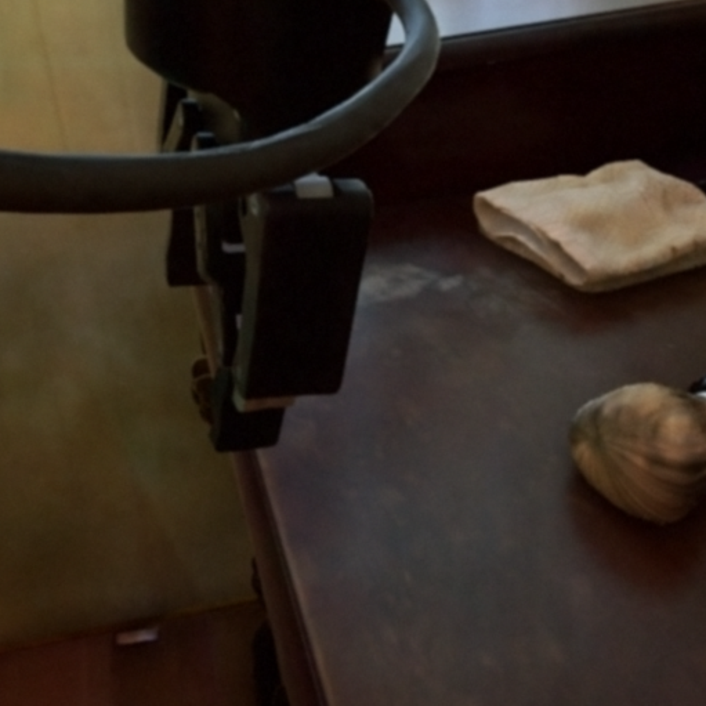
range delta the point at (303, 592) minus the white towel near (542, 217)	-19.6 centimeters
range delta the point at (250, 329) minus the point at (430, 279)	-32.0 centimeters
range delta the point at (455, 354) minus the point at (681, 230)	-6.6 centimeters
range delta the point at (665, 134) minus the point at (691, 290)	17.3 centimeters
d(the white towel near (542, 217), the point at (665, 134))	22.8 centimeters
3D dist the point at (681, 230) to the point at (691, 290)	4.2 centimeters
